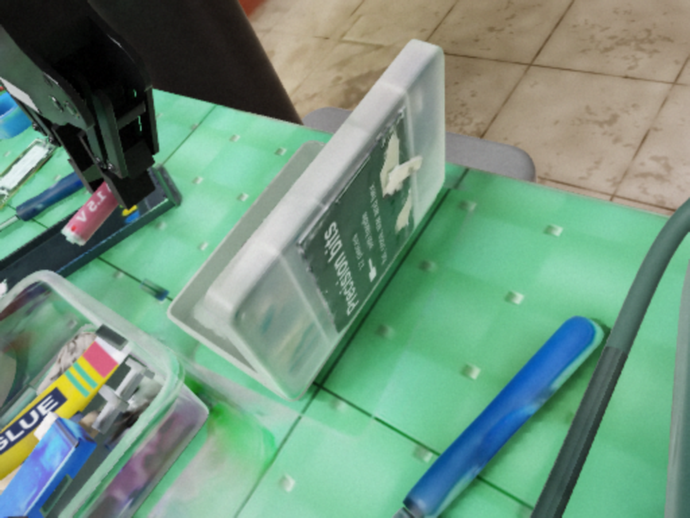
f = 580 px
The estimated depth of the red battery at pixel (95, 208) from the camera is 23.6 centimeters.
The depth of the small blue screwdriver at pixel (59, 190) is 37.7 centimeters.
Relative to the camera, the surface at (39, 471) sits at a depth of 21.8 centimeters.
